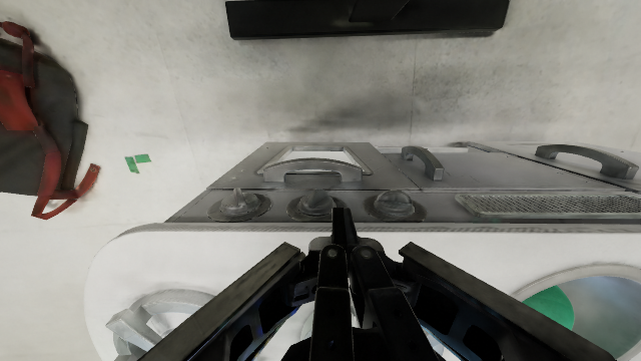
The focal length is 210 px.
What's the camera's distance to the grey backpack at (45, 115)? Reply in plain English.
50.4 cm or so.

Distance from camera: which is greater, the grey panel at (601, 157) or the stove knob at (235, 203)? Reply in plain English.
The grey panel is farther.

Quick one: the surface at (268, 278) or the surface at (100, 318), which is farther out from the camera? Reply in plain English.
The surface at (100, 318) is more distant.

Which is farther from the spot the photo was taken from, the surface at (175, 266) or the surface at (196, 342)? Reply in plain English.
Looks like the surface at (175, 266).

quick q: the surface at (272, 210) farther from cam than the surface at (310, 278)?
yep

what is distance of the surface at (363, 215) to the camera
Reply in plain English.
19.5 cm.

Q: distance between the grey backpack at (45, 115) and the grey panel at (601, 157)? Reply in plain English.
It's about 107.1 cm.

